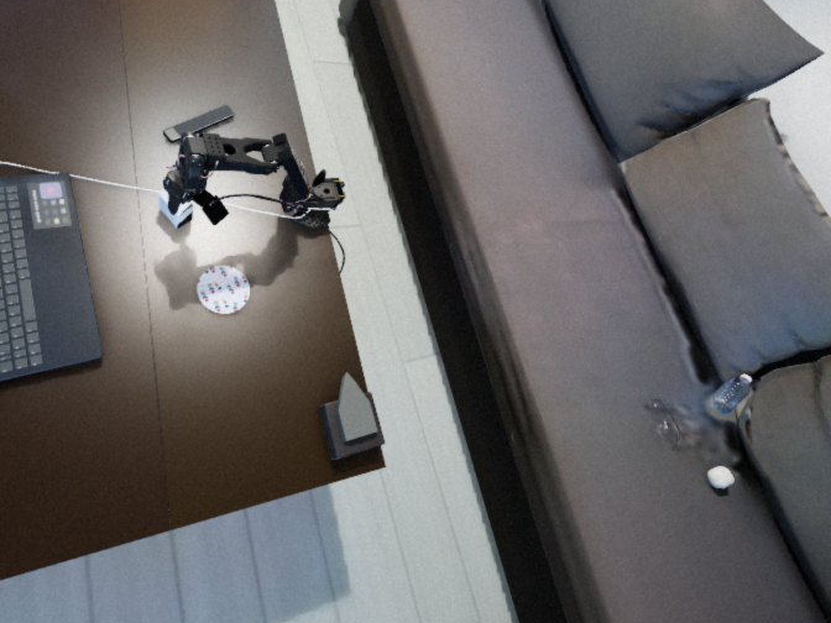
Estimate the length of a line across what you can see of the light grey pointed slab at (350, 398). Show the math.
Actual size ≈ 11.5 cm
Opposite edges: (344, 374), (360, 436)
Size in pixels = √((360 − 344)² + (436 − 374)²) = 64 px
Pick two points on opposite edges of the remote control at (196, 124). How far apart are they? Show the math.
Actual size ≈ 16.7 cm
Opposite edges: (165, 137), (232, 110)
Size in pixels = √((232 − 165)² + (137 − 110)²) = 72 px
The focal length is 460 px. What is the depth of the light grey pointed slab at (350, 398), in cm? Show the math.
Distance from the camera = focal length × actual size / size in pixels = 460 × 11.5 / 64 = 82.7 cm
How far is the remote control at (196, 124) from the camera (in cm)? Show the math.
Distance from the camera = focal length × actual size / size in pixels = 460 × 16.7 / 72 = 106.7 cm
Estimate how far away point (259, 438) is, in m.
0.817
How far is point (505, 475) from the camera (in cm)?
121.0
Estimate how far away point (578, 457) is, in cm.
103.5
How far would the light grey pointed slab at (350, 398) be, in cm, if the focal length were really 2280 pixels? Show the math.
Distance from the camera = focal length × actual size / size in pixels = 2280 × 11.5 / 64 = 409.7 cm
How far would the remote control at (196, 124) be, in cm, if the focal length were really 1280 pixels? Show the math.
Distance from the camera = focal length × actual size / size in pixels = 1280 × 16.7 / 72 = 296.9 cm
